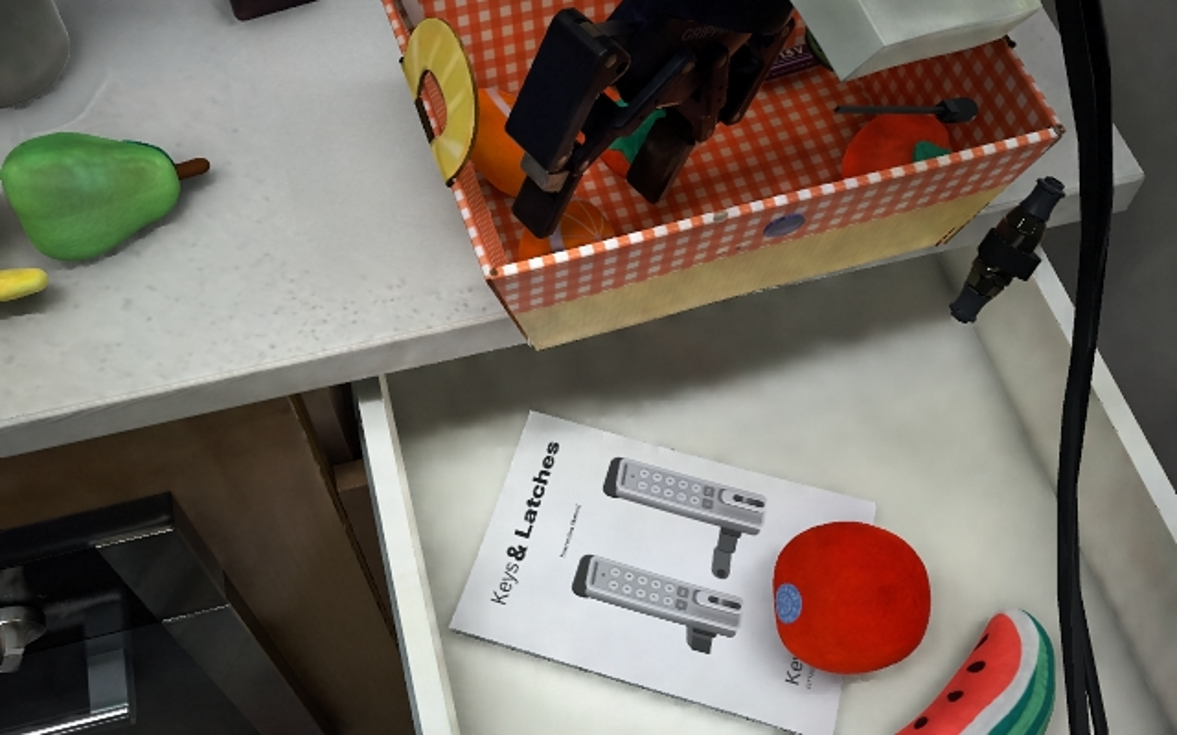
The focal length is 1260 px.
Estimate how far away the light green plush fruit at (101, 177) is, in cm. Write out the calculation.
Real size ≈ 7.3 cm
Edge pixels: (20, 218), (160, 148)
Apparent size = √((160 - 20)² + (218 - 148)²) = 157 px
Distance = focal length × real size / apparent size = 1260 × 7.3 / 157 = 58.6 cm
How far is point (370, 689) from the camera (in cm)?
111.9
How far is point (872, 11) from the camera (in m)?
0.409
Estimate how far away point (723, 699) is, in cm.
67.1
